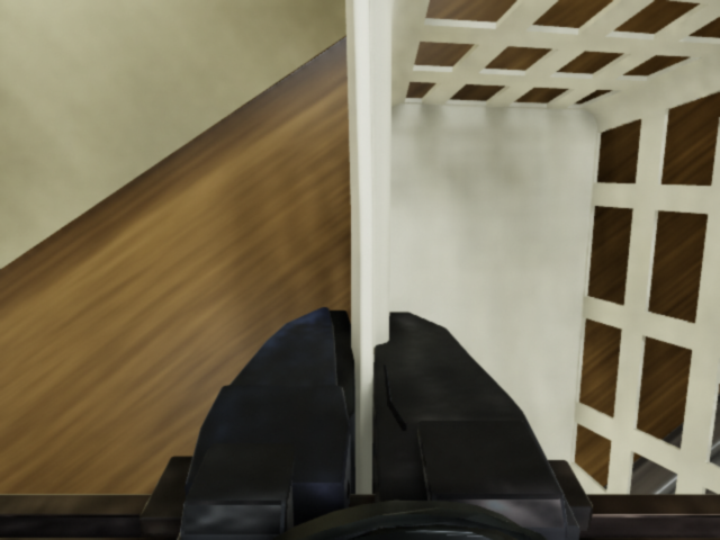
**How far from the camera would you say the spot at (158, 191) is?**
14.0 cm.

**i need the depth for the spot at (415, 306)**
14.2 cm.

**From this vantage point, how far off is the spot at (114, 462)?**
15.0 cm.

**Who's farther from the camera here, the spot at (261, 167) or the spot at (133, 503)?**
The spot at (261, 167).

